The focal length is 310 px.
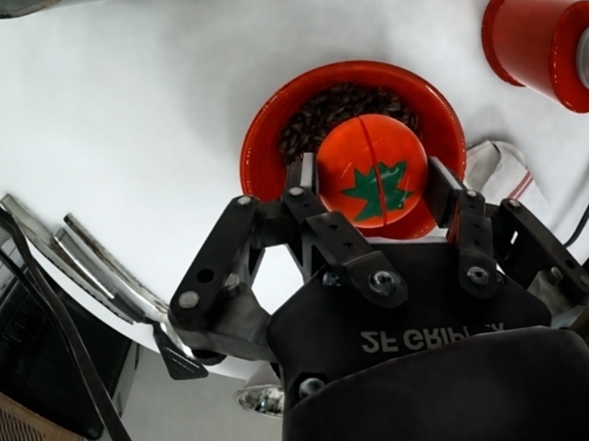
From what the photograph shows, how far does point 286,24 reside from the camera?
0.20 meters

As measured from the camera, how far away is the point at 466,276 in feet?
0.24

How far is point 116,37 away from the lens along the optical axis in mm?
199

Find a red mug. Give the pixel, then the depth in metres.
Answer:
[544, 54], 0.127 metres

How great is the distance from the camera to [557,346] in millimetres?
34

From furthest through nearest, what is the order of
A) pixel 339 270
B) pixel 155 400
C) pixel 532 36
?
pixel 155 400 → pixel 532 36 → pixel 339 270

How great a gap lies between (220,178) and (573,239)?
1.340 ft

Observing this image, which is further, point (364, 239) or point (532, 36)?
point (532, 36)

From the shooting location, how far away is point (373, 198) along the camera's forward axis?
14.0cm

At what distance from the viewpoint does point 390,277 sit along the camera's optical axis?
0.231 ft

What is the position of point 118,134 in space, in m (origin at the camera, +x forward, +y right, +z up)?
(0.254, -0.165, 0.078)

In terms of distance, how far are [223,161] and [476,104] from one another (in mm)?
228

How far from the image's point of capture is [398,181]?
0.14 metres

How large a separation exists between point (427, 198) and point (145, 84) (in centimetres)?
23.1

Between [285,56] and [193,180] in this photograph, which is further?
[193,180]

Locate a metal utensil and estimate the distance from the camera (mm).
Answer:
(133,285), 386 mm

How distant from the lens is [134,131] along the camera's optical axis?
0.25 m

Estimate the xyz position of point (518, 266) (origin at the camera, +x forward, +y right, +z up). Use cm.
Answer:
(10.2, 8.9, -1.9)

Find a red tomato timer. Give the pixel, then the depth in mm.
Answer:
[362,159], 131 mm

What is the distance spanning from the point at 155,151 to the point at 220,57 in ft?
0.35
